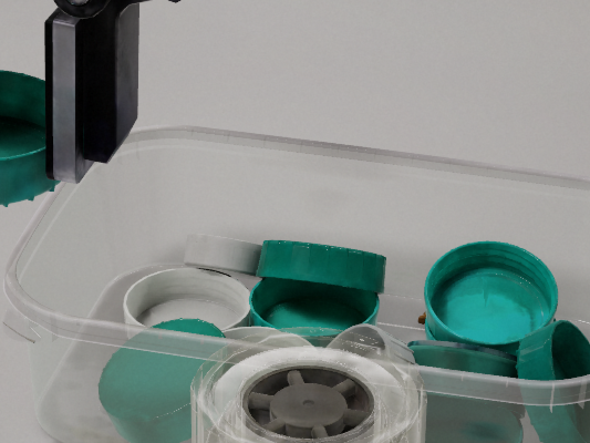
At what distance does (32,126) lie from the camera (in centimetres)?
47.3

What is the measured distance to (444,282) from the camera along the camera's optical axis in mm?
684

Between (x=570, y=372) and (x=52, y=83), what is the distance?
258 mm

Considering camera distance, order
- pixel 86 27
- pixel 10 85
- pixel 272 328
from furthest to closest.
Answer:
pixel 272 328 → pixel 10 85 → pixel 86 27

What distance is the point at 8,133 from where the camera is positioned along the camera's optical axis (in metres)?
0.470

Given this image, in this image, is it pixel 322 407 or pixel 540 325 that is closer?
pixel 322 407

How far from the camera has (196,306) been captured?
0.698 m

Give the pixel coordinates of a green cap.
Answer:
(293, 255)

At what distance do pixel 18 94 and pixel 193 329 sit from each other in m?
0.187

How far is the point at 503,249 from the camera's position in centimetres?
68.1

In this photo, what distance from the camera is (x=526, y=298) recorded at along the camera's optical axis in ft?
2.230

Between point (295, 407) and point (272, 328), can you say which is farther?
point (272, 328)

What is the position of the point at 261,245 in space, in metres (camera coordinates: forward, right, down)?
(0.696, -0.011, 0.008)

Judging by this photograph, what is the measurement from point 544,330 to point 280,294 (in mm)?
107

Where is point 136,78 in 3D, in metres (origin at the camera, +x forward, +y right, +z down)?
(0.448, -0.032, -0.029)

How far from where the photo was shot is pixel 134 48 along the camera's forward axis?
443mm

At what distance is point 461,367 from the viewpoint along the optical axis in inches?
24.24

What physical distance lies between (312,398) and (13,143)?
8.7 centimetres
